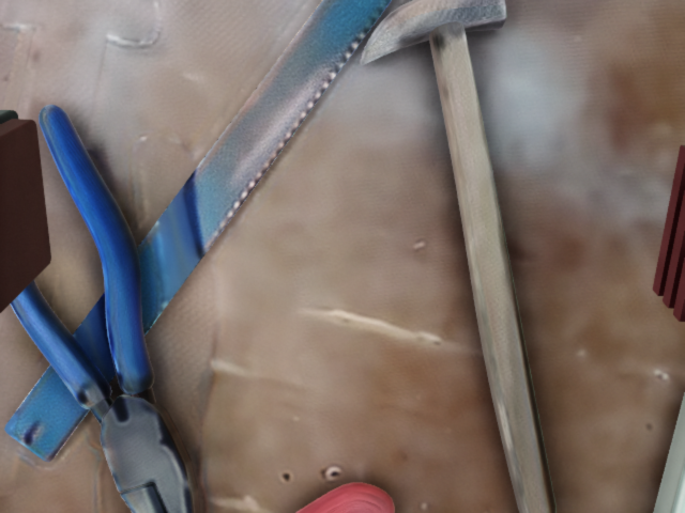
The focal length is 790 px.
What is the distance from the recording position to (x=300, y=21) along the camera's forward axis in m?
0.37

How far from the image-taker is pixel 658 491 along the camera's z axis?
1.168 ft

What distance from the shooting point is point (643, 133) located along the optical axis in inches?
14.26

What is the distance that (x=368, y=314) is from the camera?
36.3 cm

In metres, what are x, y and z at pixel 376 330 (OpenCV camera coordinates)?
(0.015, 0.034, 0.363)

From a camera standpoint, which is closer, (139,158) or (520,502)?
(520,502)

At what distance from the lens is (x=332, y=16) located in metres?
0.37

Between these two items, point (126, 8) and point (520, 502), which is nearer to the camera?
point (520, 502)

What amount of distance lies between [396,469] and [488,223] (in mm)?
119

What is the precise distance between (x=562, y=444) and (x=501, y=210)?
0.360ft

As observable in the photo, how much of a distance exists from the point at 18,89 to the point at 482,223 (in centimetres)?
22.5

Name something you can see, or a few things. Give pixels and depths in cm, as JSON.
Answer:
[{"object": "wooden handled hammer", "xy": [453, 86], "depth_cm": 34.9}, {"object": "blue hacksaw blade", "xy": [339, 21], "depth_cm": 36.6}, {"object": "blue handled pliers", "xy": [141, 454], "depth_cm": 34.8}]

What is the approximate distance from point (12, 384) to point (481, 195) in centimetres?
23.2

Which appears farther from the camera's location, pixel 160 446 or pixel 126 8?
pixel 126 8

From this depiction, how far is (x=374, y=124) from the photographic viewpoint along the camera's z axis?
366mm

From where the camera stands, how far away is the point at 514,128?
14.34 inches

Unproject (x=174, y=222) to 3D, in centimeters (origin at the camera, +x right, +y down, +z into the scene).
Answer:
(-7.7, -1.6, 36.5)

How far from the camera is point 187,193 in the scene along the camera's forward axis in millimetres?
365
